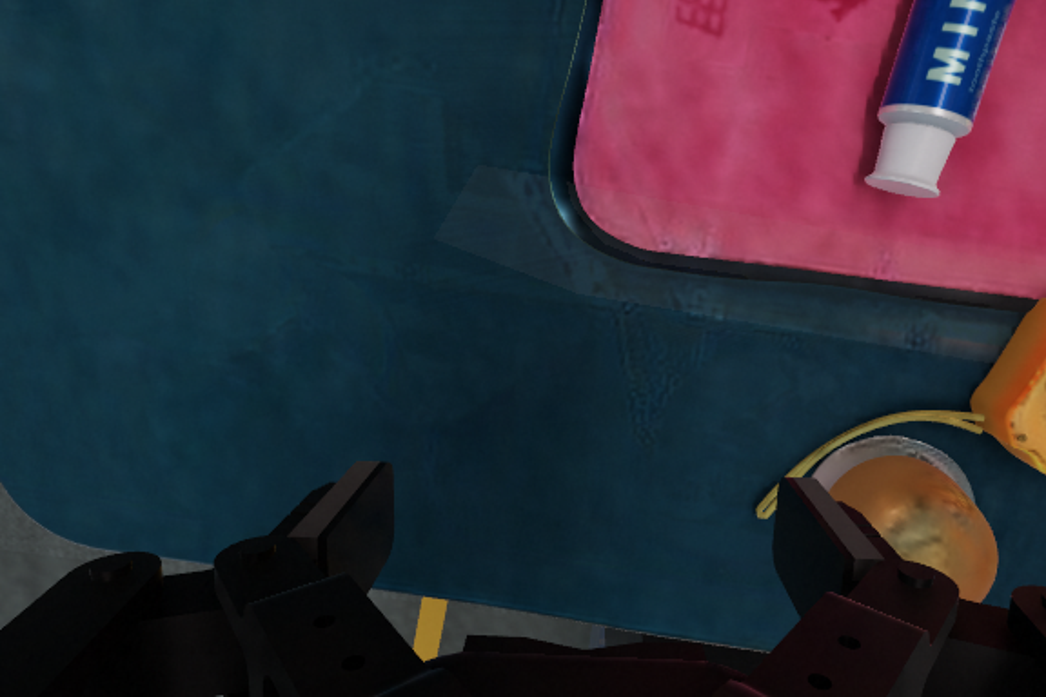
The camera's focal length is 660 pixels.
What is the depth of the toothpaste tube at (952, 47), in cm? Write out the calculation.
True span ≈ 3.7 cm
Edge pixels: (904, 32), (995, 60)
Span in pixels = √((995 − 904)² + (60 − 32)²) = 95 px
Depth = focal length × true span ÷ span in pixels = 660 × 3.7 ÷ 95 = 25.7 cm
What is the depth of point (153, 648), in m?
0.093
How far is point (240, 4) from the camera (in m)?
0.297
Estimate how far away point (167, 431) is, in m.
0.338
